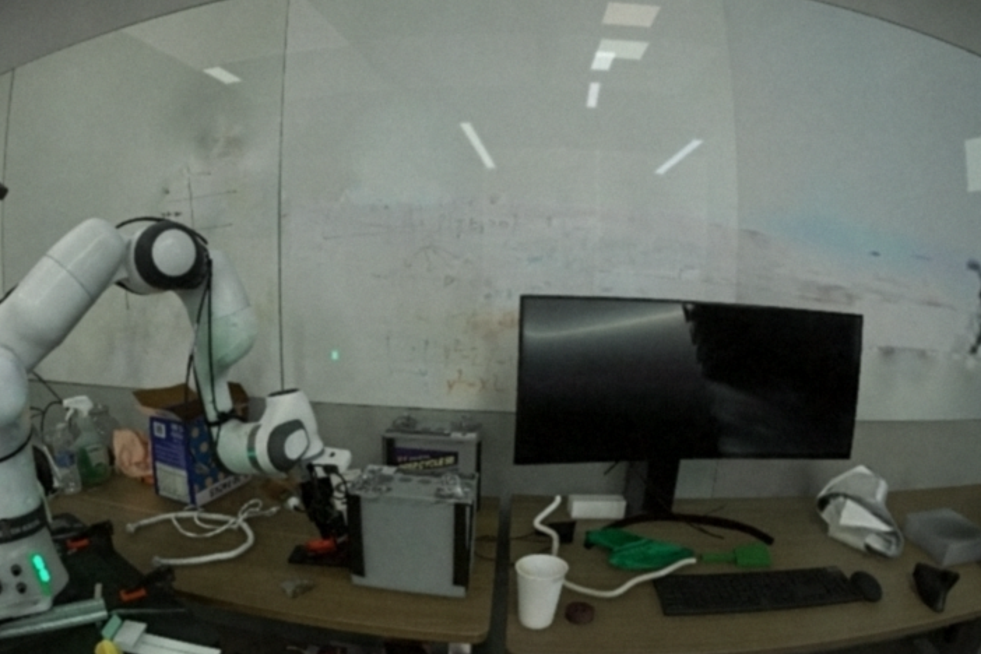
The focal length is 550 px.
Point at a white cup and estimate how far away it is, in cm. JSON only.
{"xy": [537, 594], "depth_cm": 84.9}
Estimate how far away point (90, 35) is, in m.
1.45
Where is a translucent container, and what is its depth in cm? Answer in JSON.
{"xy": [936, 537], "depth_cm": 85.3}
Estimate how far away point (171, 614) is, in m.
0.71
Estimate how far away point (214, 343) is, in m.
0.86
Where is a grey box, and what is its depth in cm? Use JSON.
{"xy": [415, 521], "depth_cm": 96.2}
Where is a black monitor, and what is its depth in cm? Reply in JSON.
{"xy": [705, 364], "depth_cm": 111.2}
